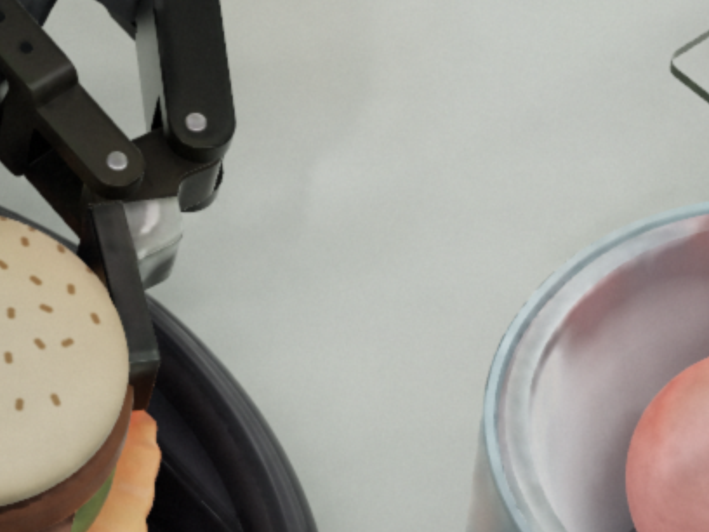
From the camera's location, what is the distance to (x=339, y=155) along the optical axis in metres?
1.194

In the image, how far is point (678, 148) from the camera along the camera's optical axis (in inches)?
47.58

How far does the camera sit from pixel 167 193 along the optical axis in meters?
1.071

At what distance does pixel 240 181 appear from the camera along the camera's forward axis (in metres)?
1.184

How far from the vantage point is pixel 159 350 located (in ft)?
3.620

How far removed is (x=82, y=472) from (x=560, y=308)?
170 millimetres

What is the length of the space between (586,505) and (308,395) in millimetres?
235

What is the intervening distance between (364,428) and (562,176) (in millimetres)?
93

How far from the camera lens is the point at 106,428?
3.405 feet

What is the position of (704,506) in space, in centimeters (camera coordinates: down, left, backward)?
(4.0, -5.8, -88.6)

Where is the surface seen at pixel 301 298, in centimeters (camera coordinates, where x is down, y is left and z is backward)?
(0.7, 1.2, -116.1)

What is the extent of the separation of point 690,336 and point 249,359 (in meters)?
0.238

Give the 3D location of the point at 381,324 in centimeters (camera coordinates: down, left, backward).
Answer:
(1.3, -0.6, -115.9)

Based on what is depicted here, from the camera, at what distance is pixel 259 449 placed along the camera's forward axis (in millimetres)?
1086

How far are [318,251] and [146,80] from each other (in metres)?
0.089

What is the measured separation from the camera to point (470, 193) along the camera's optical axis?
119.0 cm

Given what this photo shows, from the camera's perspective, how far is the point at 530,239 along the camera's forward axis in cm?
118.3
